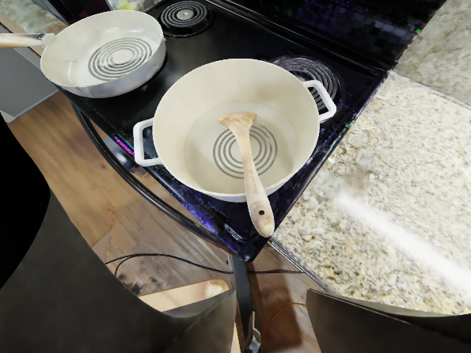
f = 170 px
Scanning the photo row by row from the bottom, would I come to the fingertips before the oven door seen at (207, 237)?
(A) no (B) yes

B

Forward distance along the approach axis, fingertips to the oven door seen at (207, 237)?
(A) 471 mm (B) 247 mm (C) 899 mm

B

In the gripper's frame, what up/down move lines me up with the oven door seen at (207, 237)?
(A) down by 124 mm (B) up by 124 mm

A

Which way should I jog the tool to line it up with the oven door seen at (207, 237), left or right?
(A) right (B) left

B

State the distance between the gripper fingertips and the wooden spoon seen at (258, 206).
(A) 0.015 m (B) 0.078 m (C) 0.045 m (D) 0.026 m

B

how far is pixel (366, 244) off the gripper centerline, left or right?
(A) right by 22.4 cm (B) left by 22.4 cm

A

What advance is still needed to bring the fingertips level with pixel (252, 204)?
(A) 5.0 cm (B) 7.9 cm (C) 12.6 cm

B

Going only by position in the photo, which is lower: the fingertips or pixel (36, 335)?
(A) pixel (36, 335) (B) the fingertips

A

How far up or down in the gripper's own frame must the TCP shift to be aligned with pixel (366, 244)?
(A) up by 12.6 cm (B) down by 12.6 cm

B

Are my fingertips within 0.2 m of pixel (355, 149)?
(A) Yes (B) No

B

